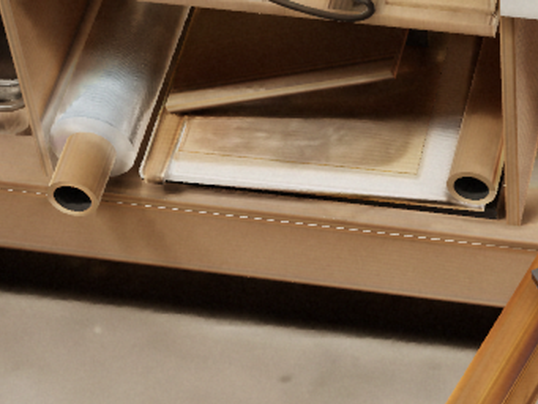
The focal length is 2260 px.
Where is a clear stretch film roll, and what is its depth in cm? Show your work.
Pixel: (125, 68)
Edge pixels: (68, 88), (149, 117)
Size in the image = sqrt((149 - 68)^2 + (117 - 88)^2) = 86 px
True size ≈ 9.1 cm
Depth = focal length * true size / size in the image = 2260 * 9.1 / 86 = 239.1 cm
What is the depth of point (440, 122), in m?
2.41
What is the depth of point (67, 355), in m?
2.60
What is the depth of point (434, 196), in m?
2.35
